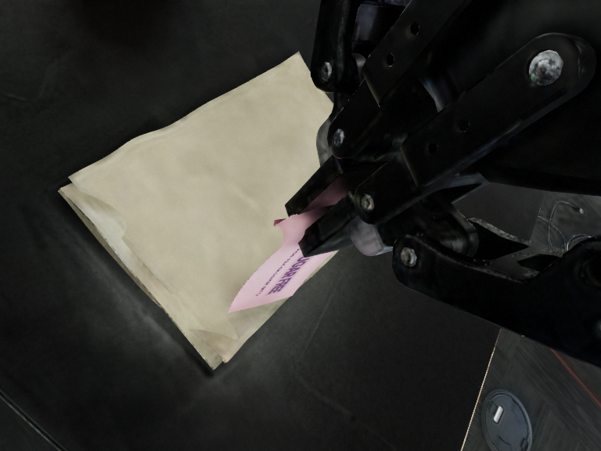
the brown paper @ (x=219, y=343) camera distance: 0.21 m.
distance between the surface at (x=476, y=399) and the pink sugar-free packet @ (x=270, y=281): 0.16 m.
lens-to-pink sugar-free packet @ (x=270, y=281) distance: 0.20 m.
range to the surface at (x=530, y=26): 0.09 m.
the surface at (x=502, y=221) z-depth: 0.35 m.
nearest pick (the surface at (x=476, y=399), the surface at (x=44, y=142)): The surface at (x=44, y=142).
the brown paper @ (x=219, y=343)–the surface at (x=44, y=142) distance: 0.12 m.
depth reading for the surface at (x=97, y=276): 0.21 m.
